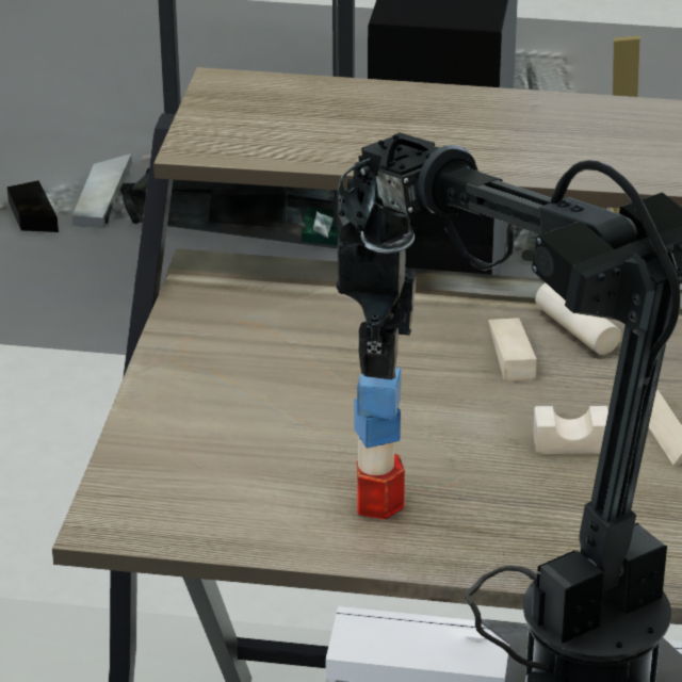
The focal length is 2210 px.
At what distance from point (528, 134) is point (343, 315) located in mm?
238

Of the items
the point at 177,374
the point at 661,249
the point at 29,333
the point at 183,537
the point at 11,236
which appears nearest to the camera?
the point at 661,249

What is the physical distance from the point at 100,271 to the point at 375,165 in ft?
6.19

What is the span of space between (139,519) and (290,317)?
1.035ft

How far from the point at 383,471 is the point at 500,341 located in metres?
0.26

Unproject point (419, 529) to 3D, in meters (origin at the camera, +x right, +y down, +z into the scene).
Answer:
(0.063, 0.150, 1.768)

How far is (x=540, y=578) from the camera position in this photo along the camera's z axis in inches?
59.76

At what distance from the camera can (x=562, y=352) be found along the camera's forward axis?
77.67 inches

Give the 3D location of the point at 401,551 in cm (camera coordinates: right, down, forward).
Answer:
(4.7, 16.6, 174.5)

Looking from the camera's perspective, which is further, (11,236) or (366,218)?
(11,236)

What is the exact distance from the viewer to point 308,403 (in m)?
1.91

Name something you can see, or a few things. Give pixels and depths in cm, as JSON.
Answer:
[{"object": "red hexagonal block", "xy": [384, 505], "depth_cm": 176.9}, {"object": "blue cube", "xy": [374, 431], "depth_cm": 173.1}, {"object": "wooden block", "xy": [548, 422], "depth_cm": 183.6}, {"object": "wooden cylinder", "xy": [368, 465], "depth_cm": 175.5}]

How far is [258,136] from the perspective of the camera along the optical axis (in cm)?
203.0

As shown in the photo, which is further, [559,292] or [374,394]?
[374,394]

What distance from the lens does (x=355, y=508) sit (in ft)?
5.87

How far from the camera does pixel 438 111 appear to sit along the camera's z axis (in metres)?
2.07

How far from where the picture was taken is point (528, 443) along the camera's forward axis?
1.86m

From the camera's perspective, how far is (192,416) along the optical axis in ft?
6.22
